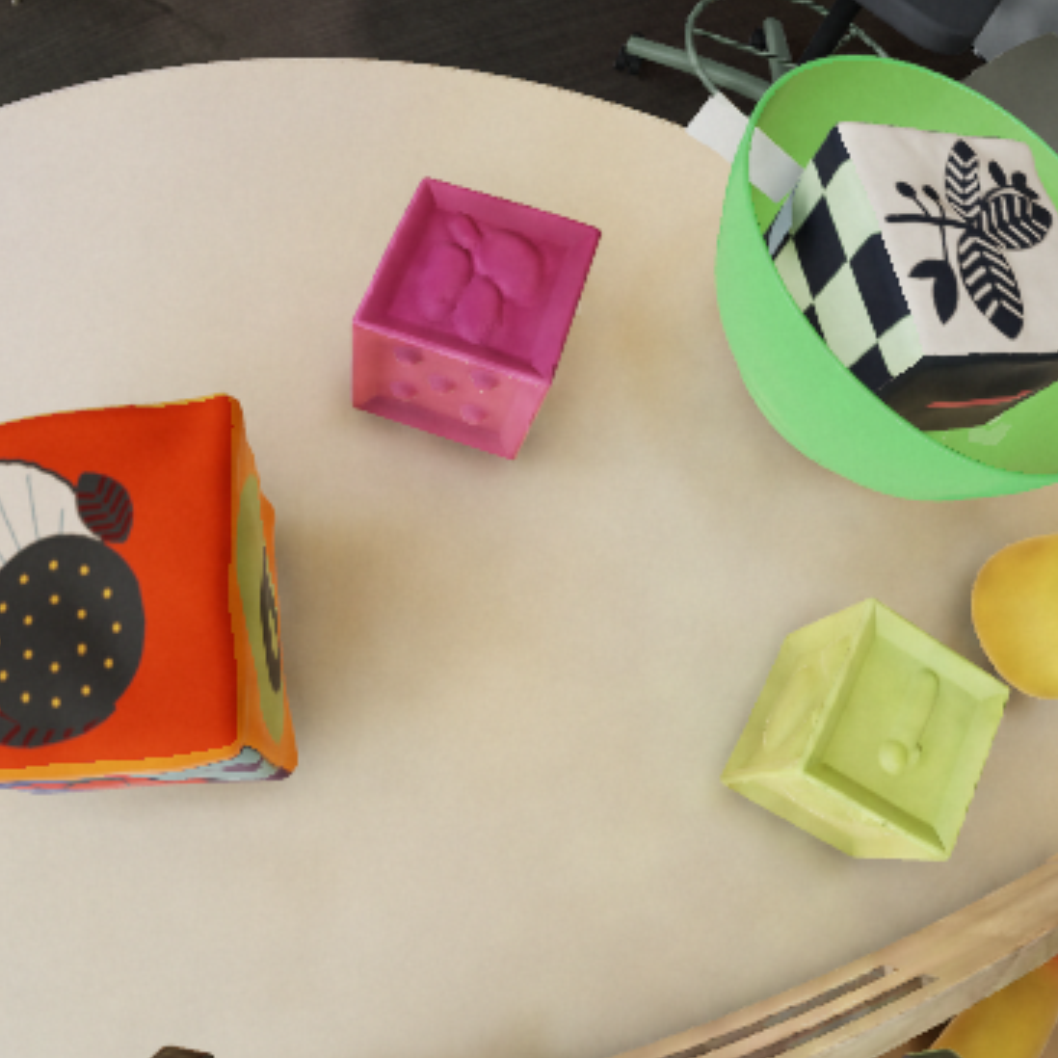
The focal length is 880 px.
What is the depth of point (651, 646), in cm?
26.6
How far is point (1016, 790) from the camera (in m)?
0.282
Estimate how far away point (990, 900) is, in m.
0.261
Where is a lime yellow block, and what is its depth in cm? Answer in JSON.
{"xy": [917, 724], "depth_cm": 22.0}
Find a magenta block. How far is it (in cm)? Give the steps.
Position in the image: (469, 330)
Endpoints: (370, 283), (563, 347)
Apparent span = √((563 − 370)² + (347 − 283)²) = 203 px
Physical span ≈ 5.3 cm
Distance = focal length × physical span / apparent span = 880 × 5.3 / 203 = 23.0 cm
